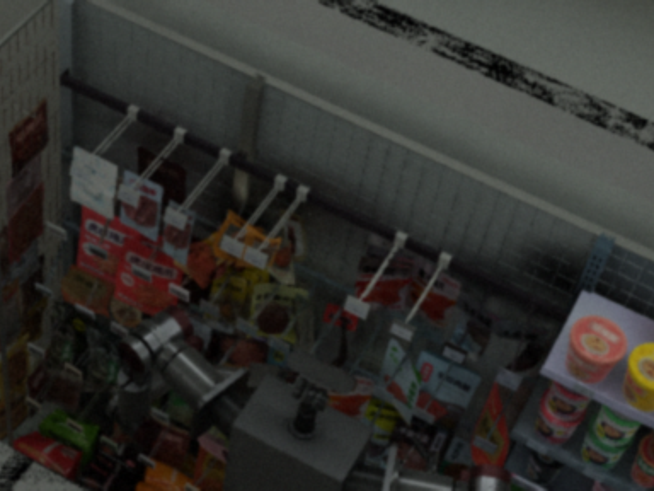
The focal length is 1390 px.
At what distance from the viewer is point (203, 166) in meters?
3.836

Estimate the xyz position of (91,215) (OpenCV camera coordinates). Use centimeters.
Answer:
(-66.4, -8.4, 391.1)

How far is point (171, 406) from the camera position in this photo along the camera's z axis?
4455 millimetres

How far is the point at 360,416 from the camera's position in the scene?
367.9cm

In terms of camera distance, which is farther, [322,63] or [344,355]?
[344,355]

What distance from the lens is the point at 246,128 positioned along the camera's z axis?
3.610 metres

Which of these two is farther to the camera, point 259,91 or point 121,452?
point 121,452

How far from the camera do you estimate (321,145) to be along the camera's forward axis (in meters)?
3.564

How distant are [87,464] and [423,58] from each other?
2.591 m

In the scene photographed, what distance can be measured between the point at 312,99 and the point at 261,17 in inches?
31.09

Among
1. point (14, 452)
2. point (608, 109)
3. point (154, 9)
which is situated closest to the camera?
point (14, 452)

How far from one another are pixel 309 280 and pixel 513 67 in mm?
1383

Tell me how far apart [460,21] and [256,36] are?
23.92 inches

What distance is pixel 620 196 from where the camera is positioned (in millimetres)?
3404

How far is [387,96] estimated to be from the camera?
3546mm

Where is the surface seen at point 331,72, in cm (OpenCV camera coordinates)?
(1.1, -44.6, 358.3)

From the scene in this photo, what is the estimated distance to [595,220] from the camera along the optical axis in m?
3.494
